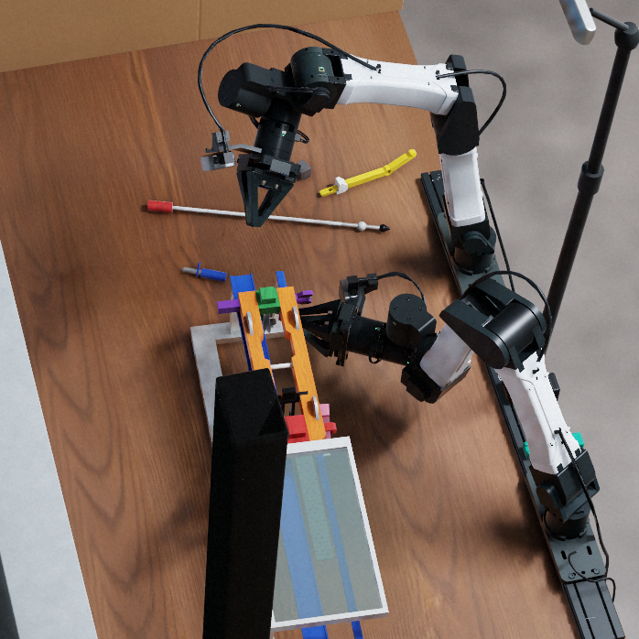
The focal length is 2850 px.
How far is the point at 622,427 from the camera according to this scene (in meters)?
5.32

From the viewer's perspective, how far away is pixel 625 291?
5.50 m

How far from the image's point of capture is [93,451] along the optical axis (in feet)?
14.29

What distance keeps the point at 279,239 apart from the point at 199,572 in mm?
634

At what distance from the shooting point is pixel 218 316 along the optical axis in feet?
14.81

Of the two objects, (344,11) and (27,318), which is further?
(344,11)

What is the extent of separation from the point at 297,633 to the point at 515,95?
1.87m

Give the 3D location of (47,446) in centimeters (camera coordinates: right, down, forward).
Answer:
(-37.2, 17.3, 389.6)

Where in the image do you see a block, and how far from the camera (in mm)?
(271, 300), 4320 mm

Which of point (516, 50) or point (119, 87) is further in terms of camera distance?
point (516, 50)

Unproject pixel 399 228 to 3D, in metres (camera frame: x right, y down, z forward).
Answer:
(0.130, -0.148, 4.637)

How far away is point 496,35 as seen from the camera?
19.234ft

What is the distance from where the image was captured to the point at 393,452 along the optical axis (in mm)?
4387

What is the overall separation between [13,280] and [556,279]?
0.90 metres

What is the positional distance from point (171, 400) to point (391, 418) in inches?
13.44

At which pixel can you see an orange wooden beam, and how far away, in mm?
(245, 301), 4325 mm

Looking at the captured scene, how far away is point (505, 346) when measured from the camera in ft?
13.31

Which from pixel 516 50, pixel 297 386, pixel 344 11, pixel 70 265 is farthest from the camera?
pixel 516 50

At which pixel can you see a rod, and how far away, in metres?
(168, 208), 4.615 metres

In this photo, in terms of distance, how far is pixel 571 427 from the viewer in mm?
5316
